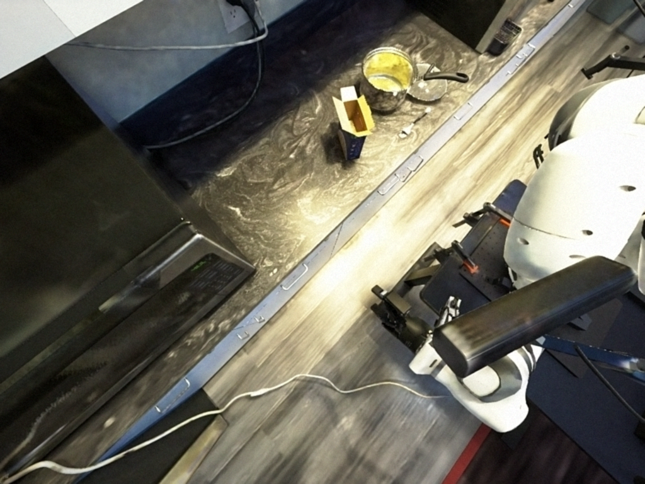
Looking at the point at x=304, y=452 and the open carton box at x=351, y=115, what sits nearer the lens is the open carton box at x=351, y=115.
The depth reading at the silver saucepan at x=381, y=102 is 765 mm.
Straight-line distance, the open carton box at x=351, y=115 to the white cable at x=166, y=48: 478 mm.
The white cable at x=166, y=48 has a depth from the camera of 517 mm.
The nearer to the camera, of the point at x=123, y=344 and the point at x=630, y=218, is the point at x=630, y=218.
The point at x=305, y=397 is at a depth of 1355 mm.
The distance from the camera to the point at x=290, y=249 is 681 mm.
